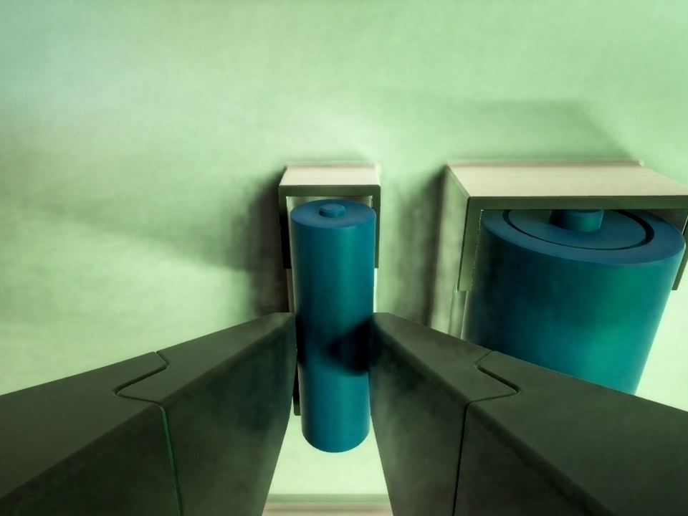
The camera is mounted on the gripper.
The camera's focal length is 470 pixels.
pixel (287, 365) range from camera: 7.7 centimeters.
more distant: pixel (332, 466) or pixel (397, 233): Pixel (332, 466).
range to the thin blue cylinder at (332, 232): 7.3 centimeters.
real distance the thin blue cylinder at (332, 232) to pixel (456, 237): 2.5 centimeters.
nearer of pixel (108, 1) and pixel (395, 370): Pixel (395, 370).
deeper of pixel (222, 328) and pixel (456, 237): Pixel (222, 328).
